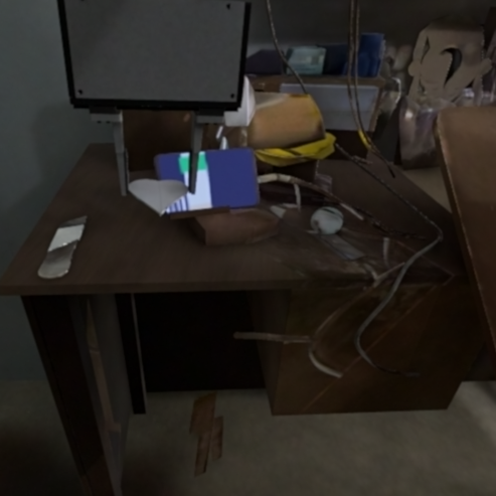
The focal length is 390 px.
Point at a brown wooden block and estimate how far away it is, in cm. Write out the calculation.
Location: (232, 225)
Opposite edges: (191, 227), (279, 220)
Apparent size = sqrt((279 - 191)**2 + (227 - 220)**2) = 88 px
True size ~ 11.4 cm
Depth = focal length * true size / apparent size = 390 * 11.4 / 88 = 50.5 cm
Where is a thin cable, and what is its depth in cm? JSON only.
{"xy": [355, 67], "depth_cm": 46.1}
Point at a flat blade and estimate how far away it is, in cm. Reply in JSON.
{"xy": [68, 234], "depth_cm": 50.2}
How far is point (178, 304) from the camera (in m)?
1.05
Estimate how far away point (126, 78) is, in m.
0.33
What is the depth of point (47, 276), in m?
0.43
